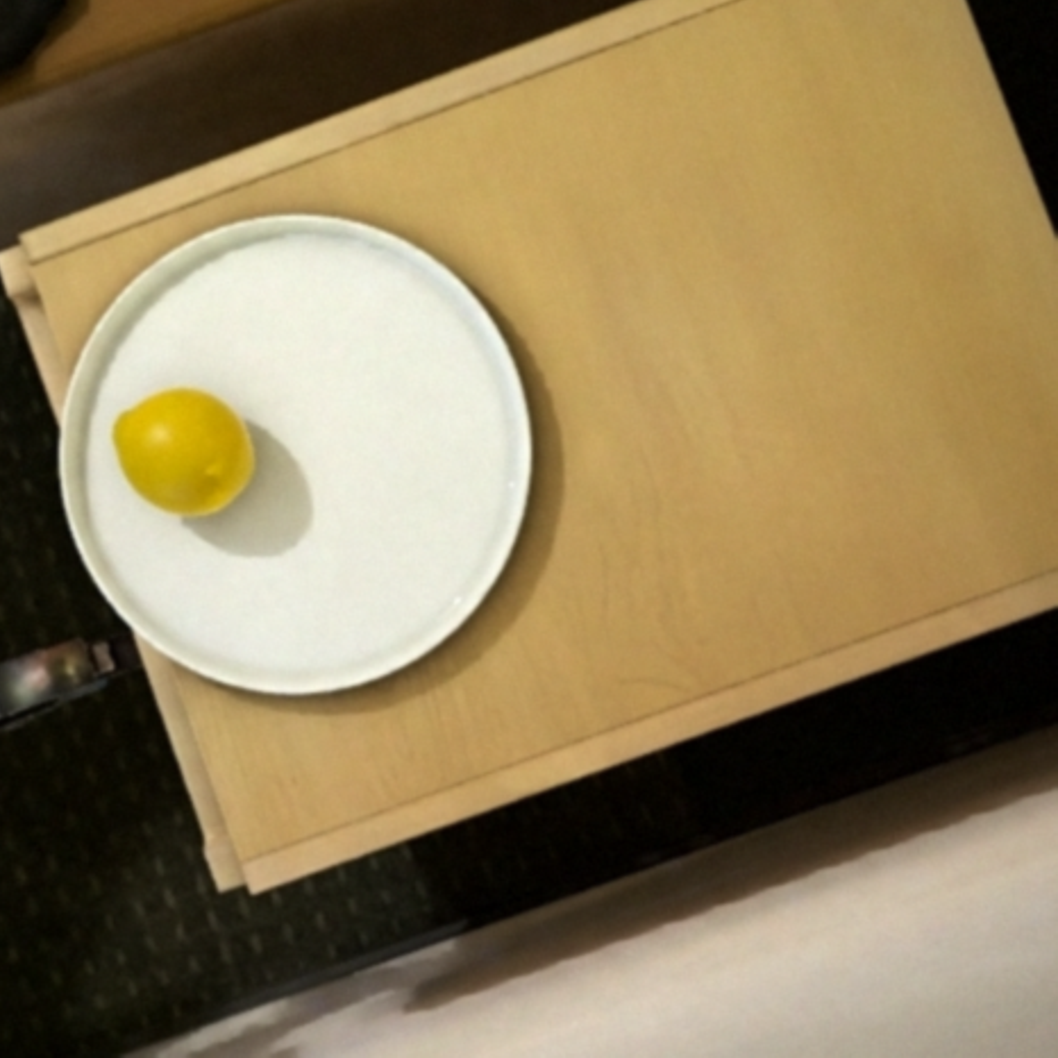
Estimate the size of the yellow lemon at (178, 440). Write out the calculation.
Real span ≈ 7.2 cm
Opposite edges: (155, 393), (214, 510)
Apparent span = sqrt((214 - 155)^2 + (510 - 393)^2) = 131 px
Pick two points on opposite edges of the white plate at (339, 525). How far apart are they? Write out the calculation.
Real span ≈ 26.5 cm
Opposite edges: (295, 216), (295, 692)
Apparent span = 692 - 216 = 476 px
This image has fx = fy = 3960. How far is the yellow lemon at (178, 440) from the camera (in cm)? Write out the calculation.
Distance = focal length * real span / apparent span = 3960 * 7.2 / 131 = 217.6 cm
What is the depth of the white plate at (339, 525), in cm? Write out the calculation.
Distance = focal length * real span / apparent span = 3960 * 26.5 / 476 = 220.5 cm
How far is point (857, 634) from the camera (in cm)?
217.4
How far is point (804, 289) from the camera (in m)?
2.188
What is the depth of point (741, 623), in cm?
218.2
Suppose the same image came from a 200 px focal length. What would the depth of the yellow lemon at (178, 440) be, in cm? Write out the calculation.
Distance = focal length * real span / apparent span = 200 * 7.2 / 131 = 11.0 cm
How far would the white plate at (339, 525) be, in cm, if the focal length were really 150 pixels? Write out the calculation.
Distance = focal length * real span / apparent span = 150 * 26.5 / 476 = 8.4 cm
